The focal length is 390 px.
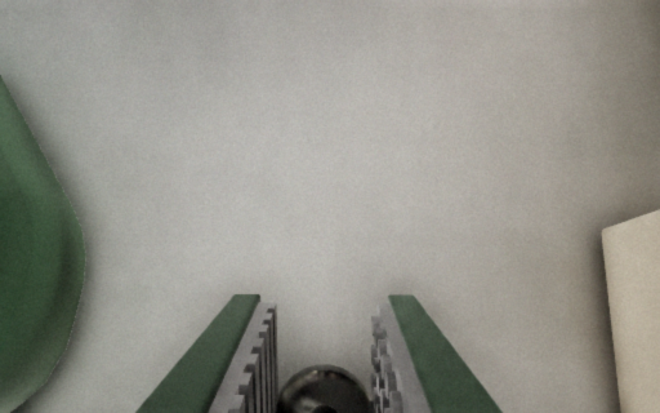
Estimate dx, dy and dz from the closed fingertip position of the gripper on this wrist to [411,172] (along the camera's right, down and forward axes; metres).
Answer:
(0.025, -0.037, 0.047)

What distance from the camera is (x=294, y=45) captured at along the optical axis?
0.408 feet

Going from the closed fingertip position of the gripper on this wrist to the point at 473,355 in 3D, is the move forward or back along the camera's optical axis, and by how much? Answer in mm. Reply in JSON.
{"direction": "forward", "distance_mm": 34}

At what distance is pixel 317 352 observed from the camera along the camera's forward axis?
10.0 cm

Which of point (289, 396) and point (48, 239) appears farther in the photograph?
point (48, 239)

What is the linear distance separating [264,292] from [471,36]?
102 millimetres

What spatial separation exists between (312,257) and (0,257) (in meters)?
0.07

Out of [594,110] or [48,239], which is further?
[594,110]

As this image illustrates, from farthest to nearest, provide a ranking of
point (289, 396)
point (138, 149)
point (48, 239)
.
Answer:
point (138, 149) → point (48, 239) → point (289, 396)

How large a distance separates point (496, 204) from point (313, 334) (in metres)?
0.06

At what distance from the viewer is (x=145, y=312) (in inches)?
4.02

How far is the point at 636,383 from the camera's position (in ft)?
0.29

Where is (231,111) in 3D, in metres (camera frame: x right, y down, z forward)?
(-0.030, -0.029, 0.118)

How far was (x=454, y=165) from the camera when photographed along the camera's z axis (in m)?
0.11

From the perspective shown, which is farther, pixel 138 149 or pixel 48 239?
pixel 138 149

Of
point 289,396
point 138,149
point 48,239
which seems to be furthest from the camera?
point 138,149

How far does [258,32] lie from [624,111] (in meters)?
0.12

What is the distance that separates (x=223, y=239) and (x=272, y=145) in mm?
31

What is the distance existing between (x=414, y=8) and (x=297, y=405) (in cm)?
12.1

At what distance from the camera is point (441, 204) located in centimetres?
11.1

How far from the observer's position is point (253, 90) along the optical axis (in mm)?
120

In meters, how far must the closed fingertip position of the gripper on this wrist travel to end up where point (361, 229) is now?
0.05

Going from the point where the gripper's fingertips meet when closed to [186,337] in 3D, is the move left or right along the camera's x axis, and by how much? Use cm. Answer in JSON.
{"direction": "left", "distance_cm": 3.6}

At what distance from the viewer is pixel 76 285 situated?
101 mm

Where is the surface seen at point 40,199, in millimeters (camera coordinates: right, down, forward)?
(-72, -2, 98)

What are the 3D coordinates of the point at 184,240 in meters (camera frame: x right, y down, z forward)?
(-0.040, 0.009, 0.107)

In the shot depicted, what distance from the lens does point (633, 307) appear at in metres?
0.09
